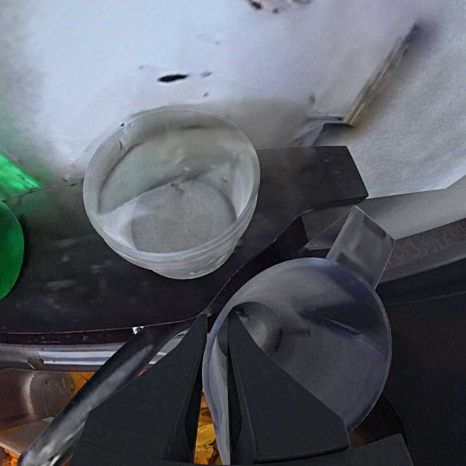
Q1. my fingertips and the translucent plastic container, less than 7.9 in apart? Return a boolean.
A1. True

